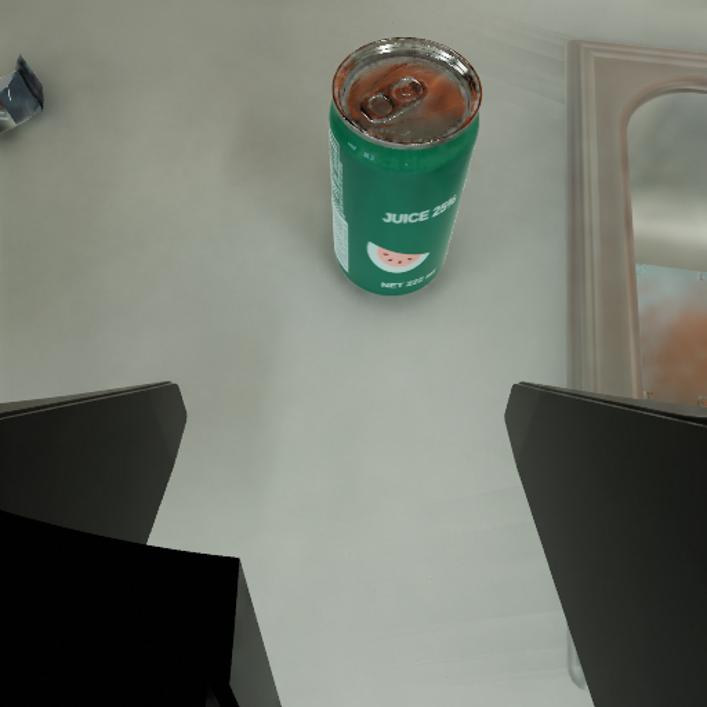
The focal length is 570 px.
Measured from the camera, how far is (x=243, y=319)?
28.3 cm

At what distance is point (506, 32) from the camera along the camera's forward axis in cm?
37.1

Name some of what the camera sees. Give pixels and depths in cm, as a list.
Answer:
- green can [385, 192]: 21.2 cm

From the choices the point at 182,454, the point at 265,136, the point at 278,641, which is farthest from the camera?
the point at 265,136

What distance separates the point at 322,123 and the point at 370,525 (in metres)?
0.232

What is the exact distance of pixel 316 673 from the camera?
0.717 feet

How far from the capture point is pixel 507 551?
23.7cm

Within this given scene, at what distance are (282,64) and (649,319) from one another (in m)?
0.308

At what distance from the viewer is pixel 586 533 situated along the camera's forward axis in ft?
0.296

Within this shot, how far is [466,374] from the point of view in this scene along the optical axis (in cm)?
27.1

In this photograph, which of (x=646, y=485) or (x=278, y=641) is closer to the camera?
(x=646, y=485)

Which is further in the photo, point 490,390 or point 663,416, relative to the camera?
point 490,390

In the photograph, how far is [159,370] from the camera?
271 mm

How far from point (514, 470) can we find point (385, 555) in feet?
0.222

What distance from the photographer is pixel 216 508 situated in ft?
0.801

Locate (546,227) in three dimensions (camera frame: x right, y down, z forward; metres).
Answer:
(0.104, -0.068, 0.307)

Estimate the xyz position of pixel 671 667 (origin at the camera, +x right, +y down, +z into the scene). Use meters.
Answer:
(0.038, 0.038, 0.068)

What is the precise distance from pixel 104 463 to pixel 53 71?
0.359 metres
